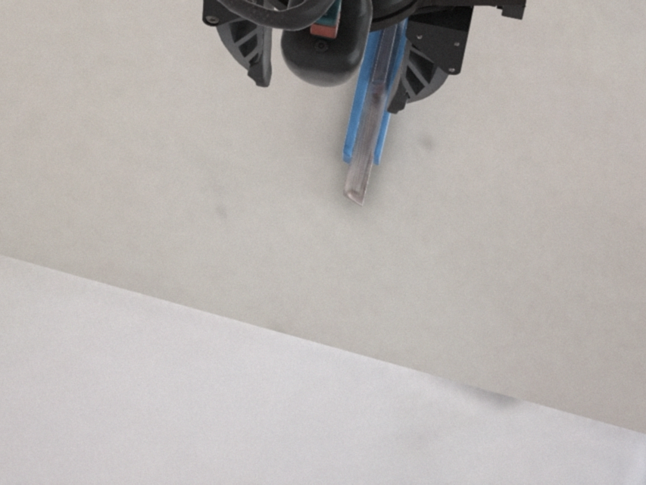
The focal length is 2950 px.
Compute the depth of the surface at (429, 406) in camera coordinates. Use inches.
About 46.8in from the camera.
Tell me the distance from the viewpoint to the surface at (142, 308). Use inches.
Roughly 47.2in from the viewpoint.
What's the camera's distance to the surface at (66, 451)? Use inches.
Its depth is about 46.5in.
